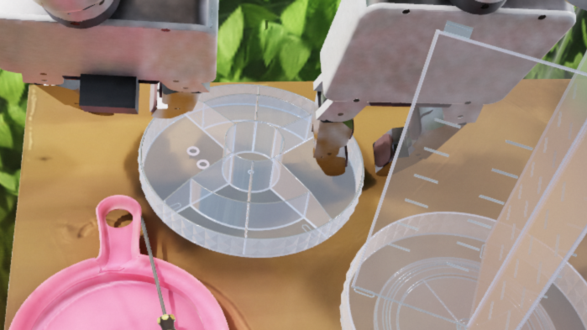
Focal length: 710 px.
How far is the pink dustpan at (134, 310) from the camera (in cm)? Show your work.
True size ≈ 16.8 cm
Opposite edges: (12, 321), (219, 304)
Size in pixels = √((219 − 12)² + (321 − 304)²) = 208 px
Depth = focal length × true size ÷ size in pixels = 710 × 16.8 ÷ 208 = 57.3 cm
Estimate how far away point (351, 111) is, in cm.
60.0
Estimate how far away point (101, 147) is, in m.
0.74
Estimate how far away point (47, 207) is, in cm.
68.4
